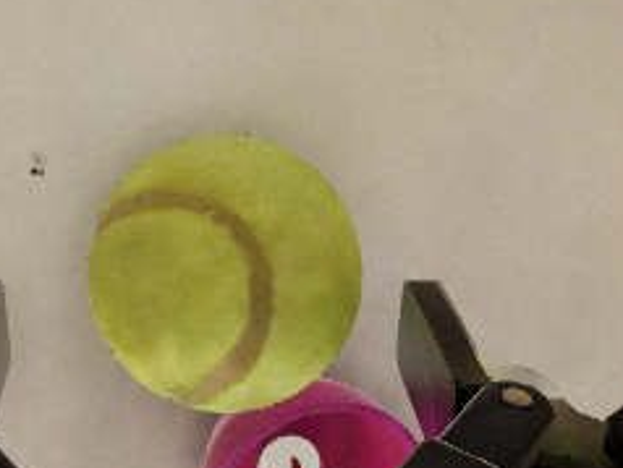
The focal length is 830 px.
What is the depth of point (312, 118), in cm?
22.5
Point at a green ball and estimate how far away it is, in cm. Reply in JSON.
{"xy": [273, 286], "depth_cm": 16.3}
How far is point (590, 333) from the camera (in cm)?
25.5
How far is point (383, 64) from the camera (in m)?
0.23
